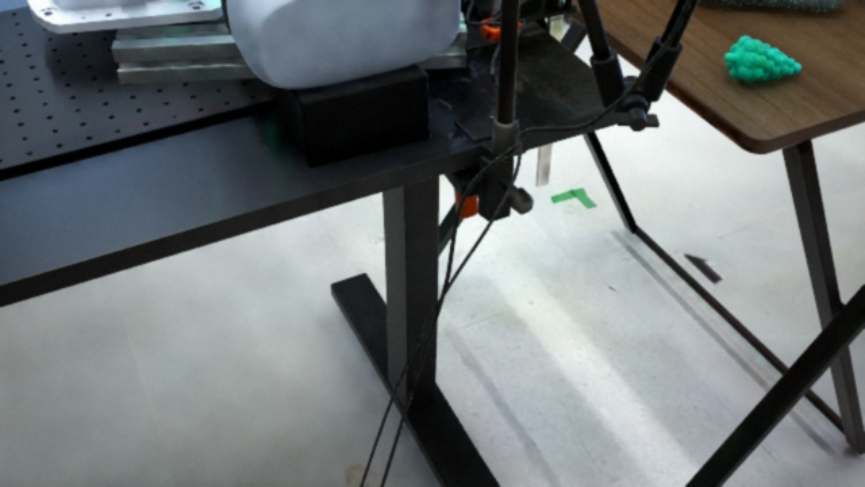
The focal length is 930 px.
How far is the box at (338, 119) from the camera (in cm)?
82.7
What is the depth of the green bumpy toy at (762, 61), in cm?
93.0
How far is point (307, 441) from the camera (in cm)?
145.6
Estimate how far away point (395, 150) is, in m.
0.818
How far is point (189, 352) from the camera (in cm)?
160.1
